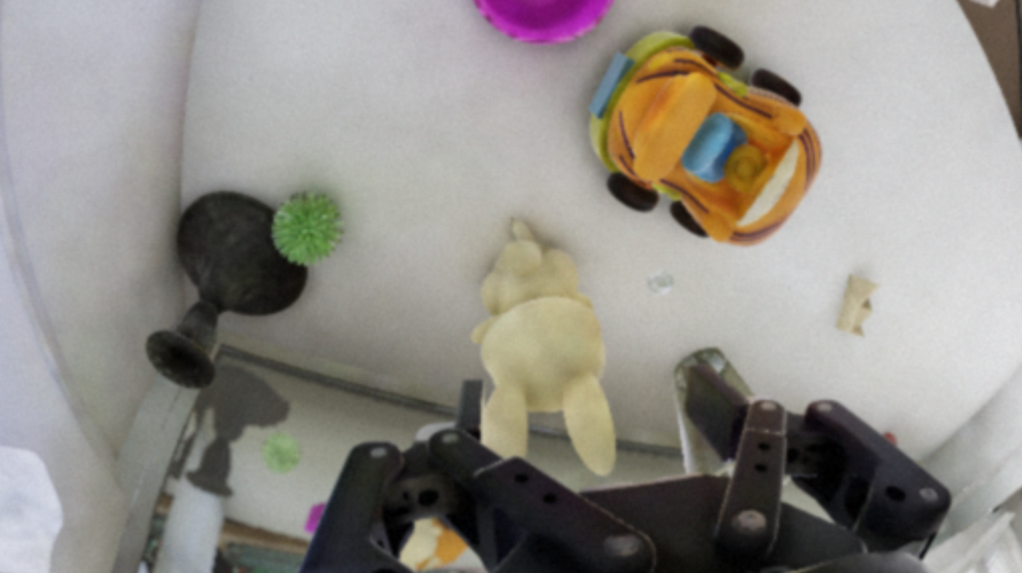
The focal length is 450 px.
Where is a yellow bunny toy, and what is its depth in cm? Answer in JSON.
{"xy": [540, 314], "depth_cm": 20.3}
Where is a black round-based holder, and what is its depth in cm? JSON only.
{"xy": [208, 248], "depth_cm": 22.4}
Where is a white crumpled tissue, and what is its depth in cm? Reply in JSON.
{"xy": [43, 505], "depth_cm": 5.9}
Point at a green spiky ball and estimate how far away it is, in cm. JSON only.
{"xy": [314, 228], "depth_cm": 21.2}
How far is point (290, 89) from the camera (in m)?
0.191
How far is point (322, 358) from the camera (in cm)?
31.3
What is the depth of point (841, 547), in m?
0.060
